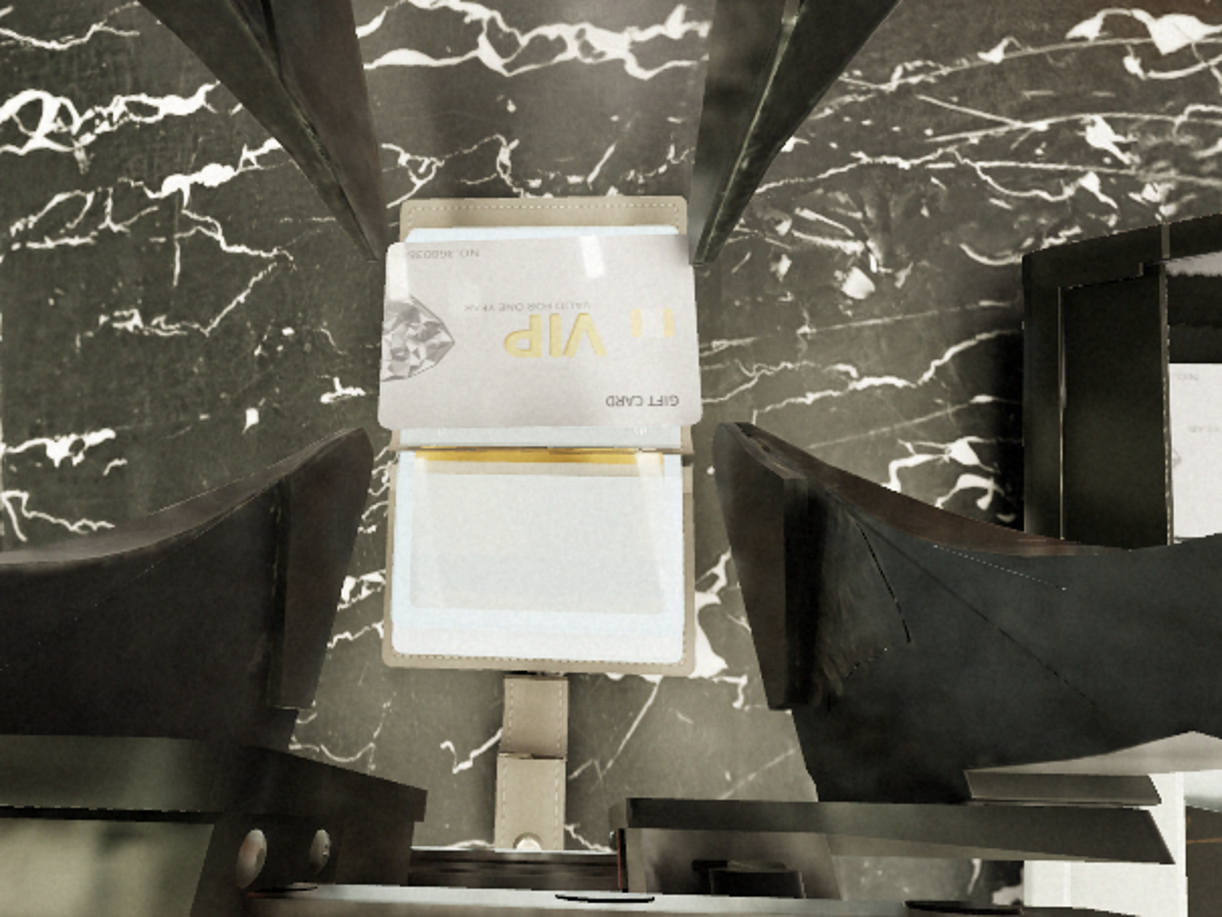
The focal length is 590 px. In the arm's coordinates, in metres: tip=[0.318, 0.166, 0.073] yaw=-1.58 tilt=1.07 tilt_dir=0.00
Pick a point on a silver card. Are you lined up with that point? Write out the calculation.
Silver card: at (552, 348)
Spot straight below the gripper: (547, 419)
Gap right in the image ~ 0.001 m
Gap up in the image ~ 0.019 m
Image right, in the arm's axes = (cos(yaw), sin(yaw)) = (cos(-1.58), sin(-1.58)) = (-0.009, -1.000)
Image up, in the arm's axes = (-sin(yaw), cos(yaw)) = (1.000, -0.009)
Move = gap right * image right + gap up * image up = 0.001 * (-0.009, -1.000) + 0.019 * (1.000, -0.009) = (0.019, -0.001) m
Target = tip + move = (0.318, 0.166) + (0.019, -0.001) = (0.337, 0.165) m
Length of the move = sqrt(0.019**2 + (-0.001)**2) = 0.019 m
Lined up (within 0.02 m)? 0.019 < 0.02, so yes
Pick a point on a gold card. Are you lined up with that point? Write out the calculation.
Gold card: at (530, 457)
Spot straight below the gripper: (547, 419)
Gap right in the image ~ -0.009 m
Gap up in the image ~ -0.009 m
Image right, in the arm's axes = (cos(yaw), sin(yaw)) = (cos(-1.58), sin(-1.58)) = (-0.009, -1.000)
Image up, in the arm's axes = (-sin(yaw), cos(yaw)) = (1.000, -0.009)
Move = gap right * image right + gap up * image up = -0.009 * (-0.009, -1.000) + (-0.009) * (1.000, -0.009) = (-0.009, 0.009) m
Target = tip + move = (0.318, 0.166) + (-0.009, 0.009) = (0.309, 0.175) m
Length of the move = sqrt((-0.009)**2 + 0.009**2) = 0.013 m
Lined up (within 0.02 m)? 0.013 < 0.02, so yes
